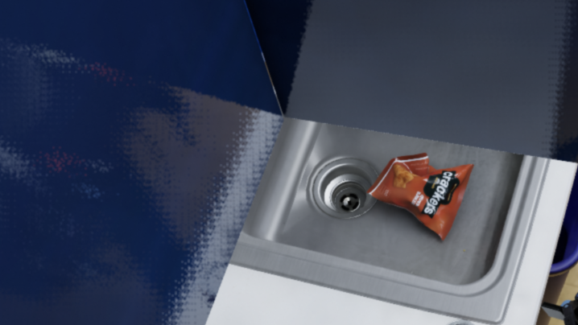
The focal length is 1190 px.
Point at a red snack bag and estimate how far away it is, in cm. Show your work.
Position in the image: (405, 187)
Edge pixels: (390, 160), (460, 204)
Span in the image = sqrt((460 - 390)^2 + (204 - 160)^2) = 83 px
Actual span: about 13.4 cm
Depth = focal length * actual span / span in the image = 1190 * 13.4 / 83 = 192.1 cm
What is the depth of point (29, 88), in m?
0.731
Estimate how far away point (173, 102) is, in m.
0.946
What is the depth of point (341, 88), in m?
1.149
